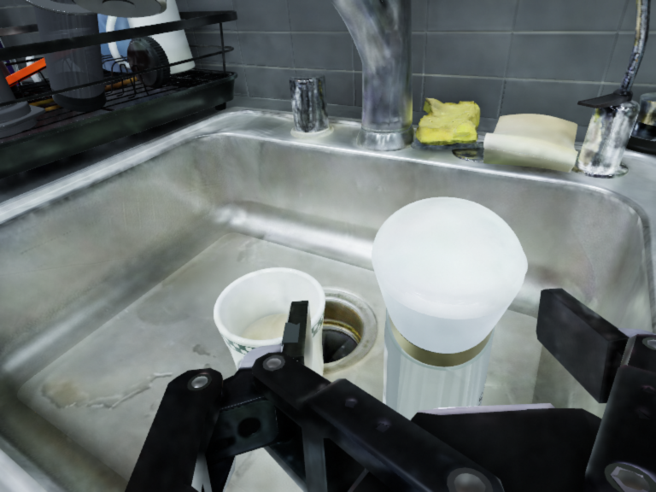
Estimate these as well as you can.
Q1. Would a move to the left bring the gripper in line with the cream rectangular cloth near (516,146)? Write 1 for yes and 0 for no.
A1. 0

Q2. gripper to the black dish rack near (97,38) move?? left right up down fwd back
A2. Left: 0.272 m / up: 0.144 m / forward: 0.311 m

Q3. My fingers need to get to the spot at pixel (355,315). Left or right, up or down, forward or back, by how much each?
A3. Left: 0.006 m / down: 0.135 m / forward: 0.240 m

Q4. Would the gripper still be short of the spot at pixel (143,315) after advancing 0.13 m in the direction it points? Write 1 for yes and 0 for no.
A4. 1

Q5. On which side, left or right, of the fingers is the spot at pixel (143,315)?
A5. Left

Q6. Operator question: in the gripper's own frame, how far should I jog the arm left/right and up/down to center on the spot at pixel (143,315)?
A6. Left: 0.232 m / down: 0.132 m

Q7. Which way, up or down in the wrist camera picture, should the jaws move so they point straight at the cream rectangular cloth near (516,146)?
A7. Up

